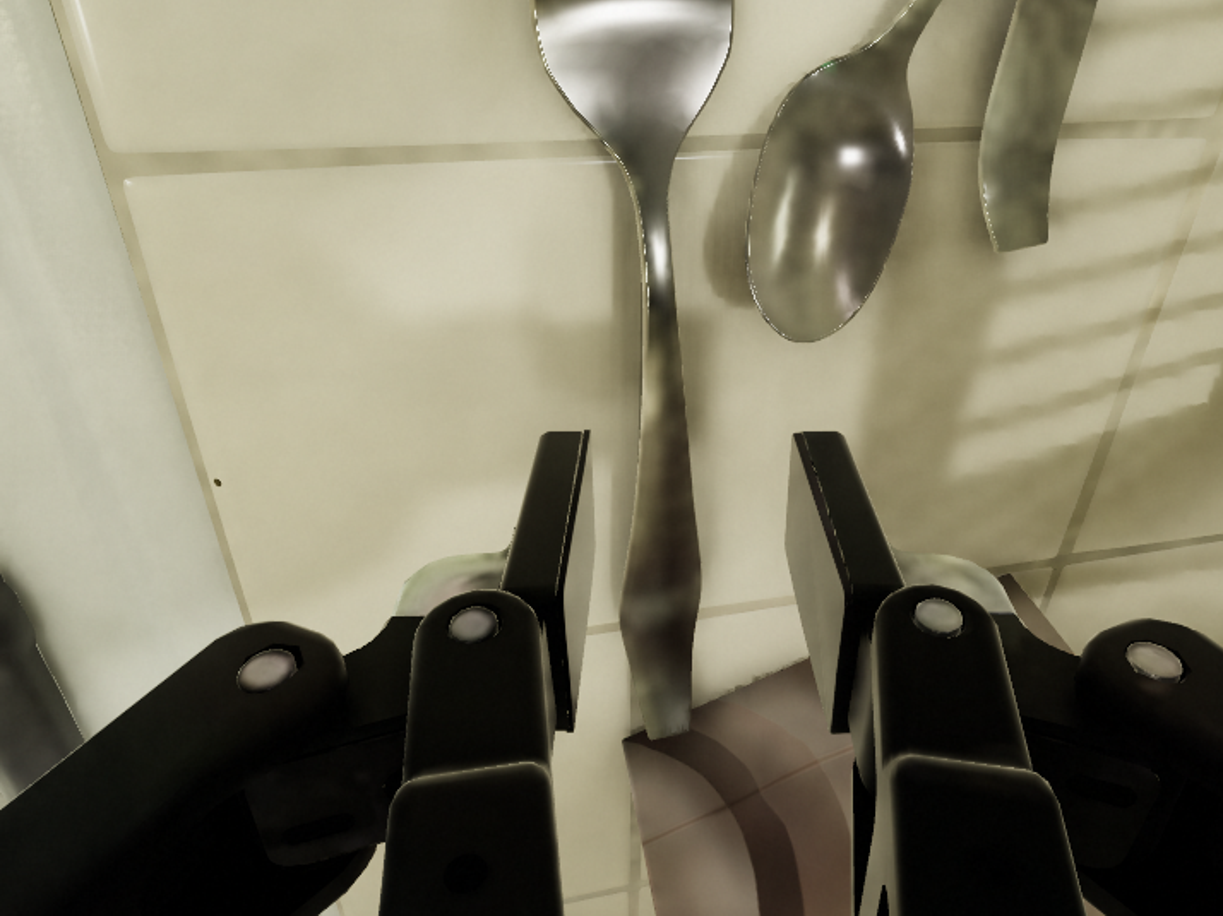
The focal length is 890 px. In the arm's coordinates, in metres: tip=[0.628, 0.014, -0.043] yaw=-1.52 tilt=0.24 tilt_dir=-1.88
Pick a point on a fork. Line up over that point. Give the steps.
Fork: pixel (608, 26)
Where the gripper would land: (651, 393)
Gap right in the image: about -0.003 m
Gap up in the image: about 0.057 m
Image right, in the arm's axes = (cos(yaw), sin(yaw)) = (cos(-1.52), sin(-1.52)) = (0.051, -0.999)
Image up, in the arm's axes = (-sin(yaw), cos(yaw)) = (0.999, 0.051)
Move = gap right * image right + gap up * image up = -0.003 * (0.051, -0.999) + 0.057 * (0.999, 0.051) = (0.057, 0.006) m
New position = tip + move = (0.628, 0.014) + (0.057, 0.006) = (0.685, 0.020) m
Length of the move = sqrt(0.057^2 + 0.006^2) = 0.057 m
Lined up to begin with (within 0.02 m)? 0.057 >= 0.02, so no
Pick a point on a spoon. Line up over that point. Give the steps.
Spoon: pixel (838, 153)
Where the gripper would land: (651, 393)
Gap right in the image: about 0.036 m
Gap up in the image: about 0.035 m
Image right, in the arm's axes = (cos(yaw), sin(yaw)) = (cos(-1.52), sin(-1.52)) = (0.051, -0.999)
Image up, in the arm's axes = (-sin(yaw), cos(yaw)) = (0.999, 0.051)
Move = gap right * image right + gap up * image up = 0.036 * (0.051, -0.999) + 0.035 * (0.999, 0.051) = (0.037, -0.034) m
New position = tip + move = (0.628, 0.014) + (0.037, -0.034) = (0.665, -0.020) m
Length of the move = sqrt(0.037^2 + (-0.034)^2) = 0.050 m
Lined up to begin with (within 0.02 m)? 0.050 >= 0.02, so no
